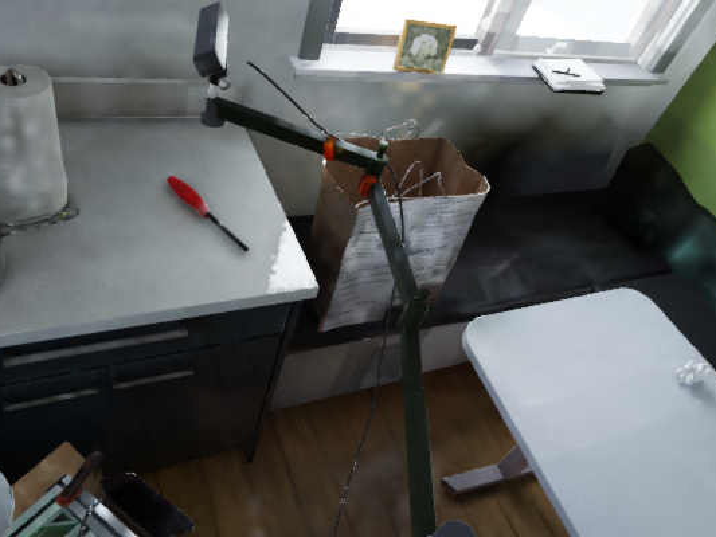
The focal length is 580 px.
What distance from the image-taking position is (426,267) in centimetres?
170.4

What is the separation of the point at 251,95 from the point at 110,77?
0.370 m

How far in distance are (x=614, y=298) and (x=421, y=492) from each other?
1421 mm

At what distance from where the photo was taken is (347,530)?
1838 millimetres

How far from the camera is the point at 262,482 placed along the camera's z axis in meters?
1.869

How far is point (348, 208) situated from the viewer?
134.3 cm

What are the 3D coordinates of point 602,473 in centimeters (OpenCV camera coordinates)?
(56.3, 47.2, 134.5)

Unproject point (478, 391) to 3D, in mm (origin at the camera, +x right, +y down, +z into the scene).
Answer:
(489, 498, 2354)

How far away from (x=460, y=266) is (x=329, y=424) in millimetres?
740

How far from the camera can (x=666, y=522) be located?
1.300 meters

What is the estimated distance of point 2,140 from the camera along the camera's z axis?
102.5 cm

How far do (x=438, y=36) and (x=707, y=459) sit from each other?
1.324 m

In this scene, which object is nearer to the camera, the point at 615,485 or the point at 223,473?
the point at 615,485

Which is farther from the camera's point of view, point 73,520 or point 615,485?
point 615,485

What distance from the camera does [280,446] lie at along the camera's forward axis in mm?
1968

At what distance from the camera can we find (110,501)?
3.272ft

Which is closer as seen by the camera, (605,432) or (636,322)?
(605,432)

